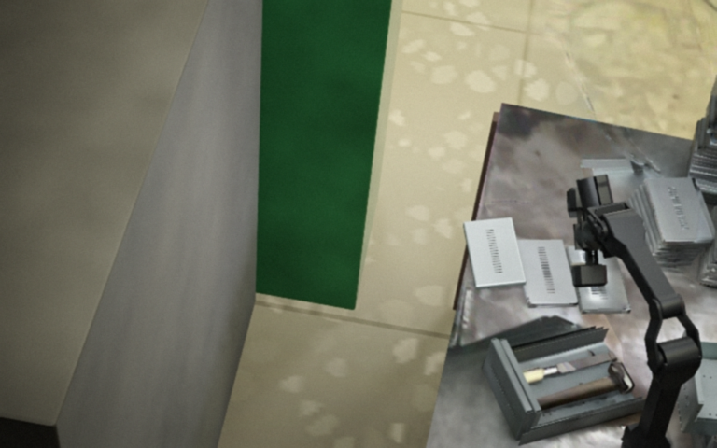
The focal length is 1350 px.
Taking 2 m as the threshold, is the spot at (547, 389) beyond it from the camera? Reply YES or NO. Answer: YES
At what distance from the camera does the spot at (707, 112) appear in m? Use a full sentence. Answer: The spot at (707, 112) lies at roughly 3.06 m from the camera.
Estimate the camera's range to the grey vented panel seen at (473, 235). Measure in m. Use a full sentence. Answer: Along the camera's viewing axis, the grey vented panel seen at (473, 235) is 2.86 m out.
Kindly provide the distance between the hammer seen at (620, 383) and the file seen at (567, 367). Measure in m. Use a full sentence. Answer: The hammer seen at (620, 383) and the file seen at (567, 367) sit about 0.11 m from each other.
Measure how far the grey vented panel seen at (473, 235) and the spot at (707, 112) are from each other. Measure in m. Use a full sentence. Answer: The real-world distance between the grey vented panel seen at (473, 235) and the spot at (707, 112) is approximately 0.64 m.
